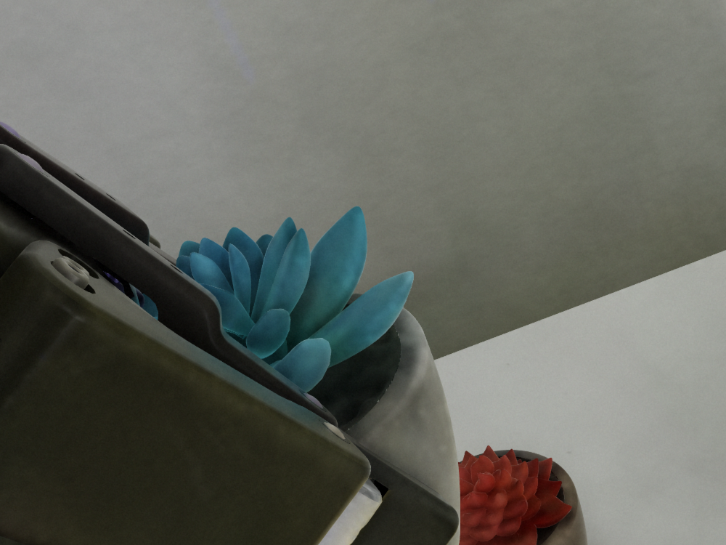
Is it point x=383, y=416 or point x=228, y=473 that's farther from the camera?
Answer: point x=383, y=416
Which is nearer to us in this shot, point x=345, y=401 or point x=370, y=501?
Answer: point x=370, y=501
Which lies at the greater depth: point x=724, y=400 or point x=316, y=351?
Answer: point x=724, y=400
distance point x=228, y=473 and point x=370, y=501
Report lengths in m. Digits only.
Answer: 0.040
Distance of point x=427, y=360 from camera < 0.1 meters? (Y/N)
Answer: N
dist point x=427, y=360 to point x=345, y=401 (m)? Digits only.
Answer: 0.018
